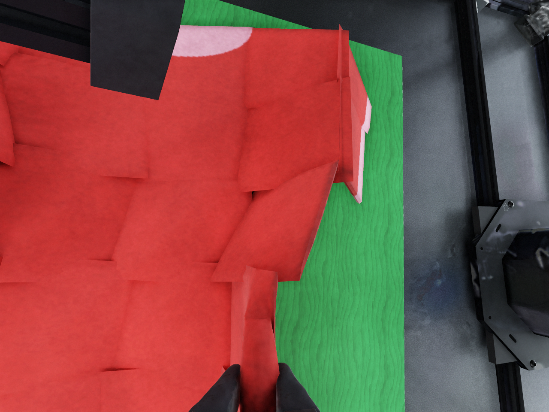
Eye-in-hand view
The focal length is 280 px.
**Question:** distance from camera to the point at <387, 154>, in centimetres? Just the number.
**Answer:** 26.6

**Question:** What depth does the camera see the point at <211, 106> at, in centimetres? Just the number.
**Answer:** 21.9

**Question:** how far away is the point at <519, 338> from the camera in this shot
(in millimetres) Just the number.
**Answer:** 333

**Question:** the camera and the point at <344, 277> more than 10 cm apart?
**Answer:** yes

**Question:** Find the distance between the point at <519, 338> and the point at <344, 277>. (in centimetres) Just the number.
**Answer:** 26.8

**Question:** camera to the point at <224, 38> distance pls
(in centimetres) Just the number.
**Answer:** 23.1

